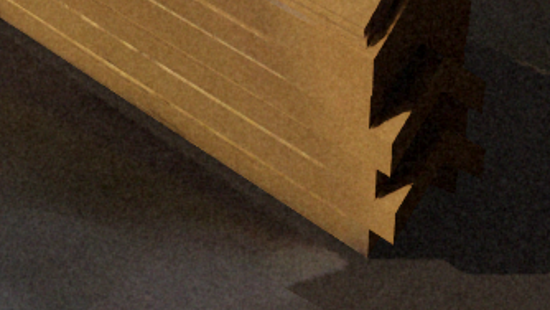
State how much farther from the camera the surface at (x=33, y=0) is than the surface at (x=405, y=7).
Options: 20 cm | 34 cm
20 cm
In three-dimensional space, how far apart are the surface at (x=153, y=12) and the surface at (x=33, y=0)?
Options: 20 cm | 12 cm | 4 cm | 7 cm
12 cm
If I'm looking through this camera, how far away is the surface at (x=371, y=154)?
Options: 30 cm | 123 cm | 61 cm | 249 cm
61 cm
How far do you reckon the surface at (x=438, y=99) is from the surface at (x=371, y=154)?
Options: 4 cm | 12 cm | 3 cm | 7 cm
4 cm
